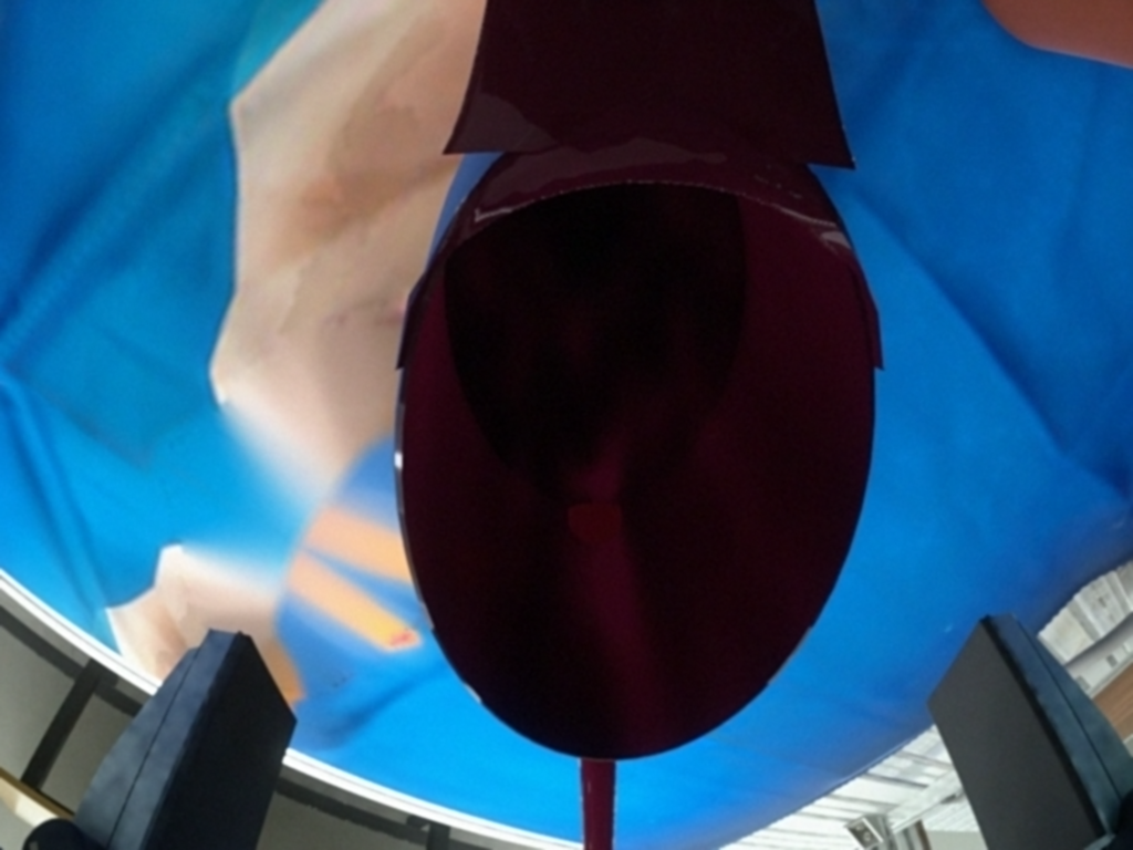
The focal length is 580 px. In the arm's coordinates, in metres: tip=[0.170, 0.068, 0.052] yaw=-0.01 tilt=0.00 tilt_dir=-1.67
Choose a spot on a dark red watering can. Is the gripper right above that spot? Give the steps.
Dark red watering can: at (607, 583)
Where the gripper would land: (589, 304)
Error right in the image ~ 0.006 m
Error up in the image ~ -0.076 m
Image right, in the arm's axes = (cos(yaw), sin(yaw)) = (cos(-0.01), sin(-0.01)) = (1.000, -0.010)
Image up, in the arm's axes = (-sin(yaw), cos(yaw)) = (0.010, 1.000)
Move = error right * image right + error up * image up = 0.006 * (1.000, -0.010) + (-0.076) * (0.010, 1.000) = (0.005, -0.076) m
Goal = tip + move = (0.170, 0.068) + (0.005, -0.076) = (0.175, -0.008) m
Distance to move = sqrt(0.005**2 + (-0.076)**2) = 0.076 m
Lined up (within 0.02 m)? 0.076 >= 0.02, so no
